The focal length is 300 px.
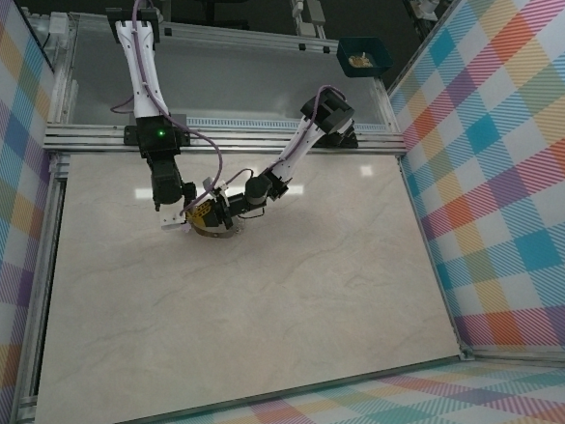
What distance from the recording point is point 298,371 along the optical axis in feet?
2.648

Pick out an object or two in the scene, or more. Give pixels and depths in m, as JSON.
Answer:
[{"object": "grey metal plate", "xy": [199, 231], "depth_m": 0.816}, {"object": "dark teal tub", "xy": [373, 50], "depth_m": 1.376}]

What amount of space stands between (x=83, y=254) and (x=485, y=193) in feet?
3.705

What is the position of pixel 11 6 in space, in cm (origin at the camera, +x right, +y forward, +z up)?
(-68.0, 73.3, 51.5)

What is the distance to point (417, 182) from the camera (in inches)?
46.00

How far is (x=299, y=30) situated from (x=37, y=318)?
1400 millimetres

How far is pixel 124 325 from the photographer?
0.748 metres

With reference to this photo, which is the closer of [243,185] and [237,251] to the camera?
[237,251]

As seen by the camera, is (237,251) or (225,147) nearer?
(237,251)

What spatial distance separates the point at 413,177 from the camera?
1.188 metres

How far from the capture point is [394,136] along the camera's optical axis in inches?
48.32

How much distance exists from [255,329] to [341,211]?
46.8 cm

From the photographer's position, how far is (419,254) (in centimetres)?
103.8

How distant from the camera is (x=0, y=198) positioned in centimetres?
67.4

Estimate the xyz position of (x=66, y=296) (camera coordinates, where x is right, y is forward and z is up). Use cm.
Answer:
(-53.4, 74.1, -20.9)

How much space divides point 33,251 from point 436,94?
133.3cm

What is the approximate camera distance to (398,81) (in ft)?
4.096
